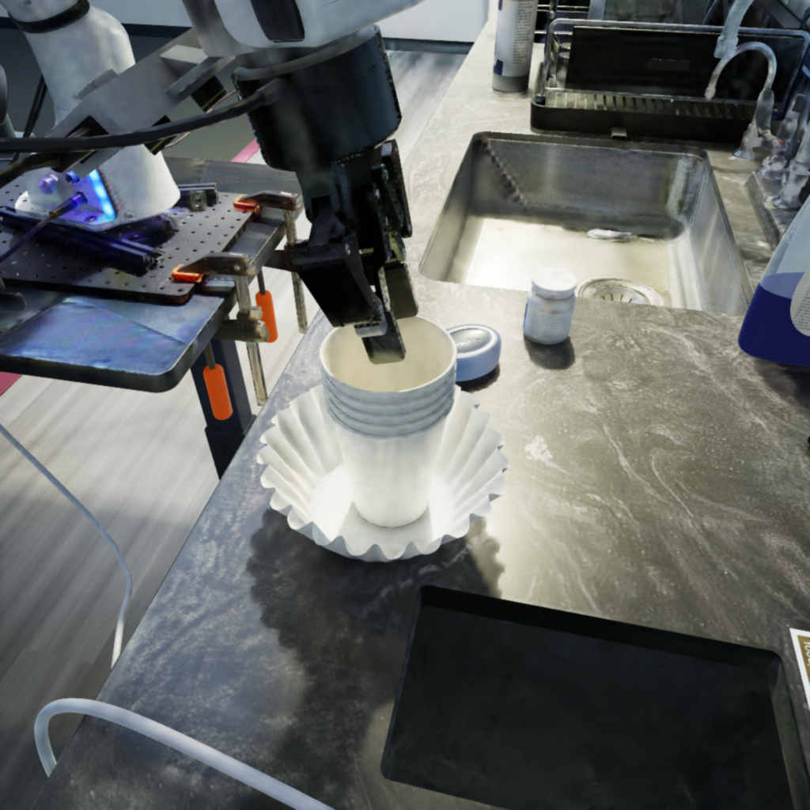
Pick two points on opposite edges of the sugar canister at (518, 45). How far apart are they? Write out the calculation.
Physical span ≈ 7.4 cm
Edges: (495, 44), (533, 47)
Span in the image = √((533 - 495)² + (47 - 44)²) = 38 px
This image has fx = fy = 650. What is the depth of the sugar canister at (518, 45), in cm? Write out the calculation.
Distance from the camera = focal length · physical span / span in the image = 650 · 7.4 / 38 = 126.6 cm
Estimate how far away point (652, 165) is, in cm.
112.7
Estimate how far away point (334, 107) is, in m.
0.292
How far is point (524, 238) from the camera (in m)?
1.159
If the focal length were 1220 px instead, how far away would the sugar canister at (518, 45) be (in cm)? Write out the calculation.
Distance from the camera = focal length · physical span / span in the image = 1220 · 7.4 / 38 = 237.6 cm
